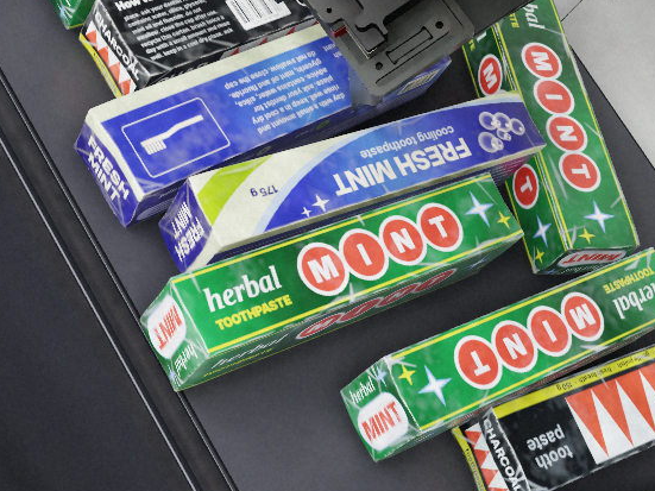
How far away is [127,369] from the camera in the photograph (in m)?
0.546

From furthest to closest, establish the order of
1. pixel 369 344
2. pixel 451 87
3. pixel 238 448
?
pixel 451 87 → pixel 369 344 → pixel 238 448

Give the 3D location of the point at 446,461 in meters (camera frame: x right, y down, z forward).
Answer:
(0.057, 0.103, 0.551)

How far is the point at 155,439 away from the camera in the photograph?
1.797 feet

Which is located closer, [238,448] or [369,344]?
[238,448]

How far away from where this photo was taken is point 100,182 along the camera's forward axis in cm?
53.1

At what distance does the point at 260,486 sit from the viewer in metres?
0.508

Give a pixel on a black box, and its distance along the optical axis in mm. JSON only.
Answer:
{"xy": [510, 430], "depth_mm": 525}

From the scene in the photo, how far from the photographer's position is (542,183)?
61.0 cm

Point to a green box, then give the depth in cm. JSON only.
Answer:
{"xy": [252, 287], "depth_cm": 49.1}

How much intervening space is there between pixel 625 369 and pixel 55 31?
12.88 inches

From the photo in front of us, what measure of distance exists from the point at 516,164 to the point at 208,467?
0.230 m

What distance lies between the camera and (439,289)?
592 millimetres

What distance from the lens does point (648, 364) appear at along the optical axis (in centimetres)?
57.6

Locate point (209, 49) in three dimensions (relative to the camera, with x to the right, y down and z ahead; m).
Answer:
(-0.057, -0.094, 0.551)

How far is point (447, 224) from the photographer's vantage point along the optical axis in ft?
1.802

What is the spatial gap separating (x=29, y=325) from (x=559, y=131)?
0.691 meters

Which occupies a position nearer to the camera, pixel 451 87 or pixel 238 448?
pixel 238 448

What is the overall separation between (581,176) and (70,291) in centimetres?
27.6
